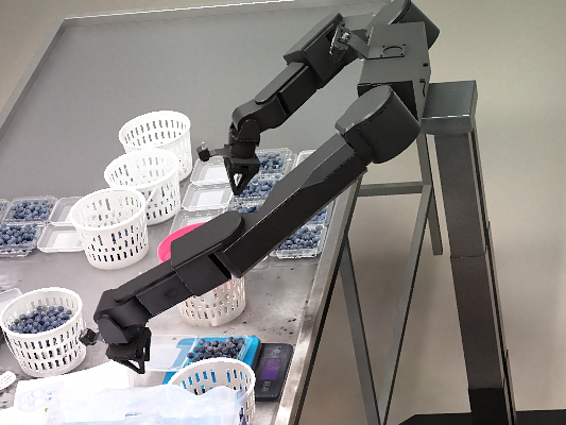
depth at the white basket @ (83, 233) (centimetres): 450
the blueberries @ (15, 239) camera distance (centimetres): 466
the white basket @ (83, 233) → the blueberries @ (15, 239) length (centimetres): 24
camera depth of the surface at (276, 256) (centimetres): 447
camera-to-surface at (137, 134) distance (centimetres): 509
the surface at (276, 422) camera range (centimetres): 389
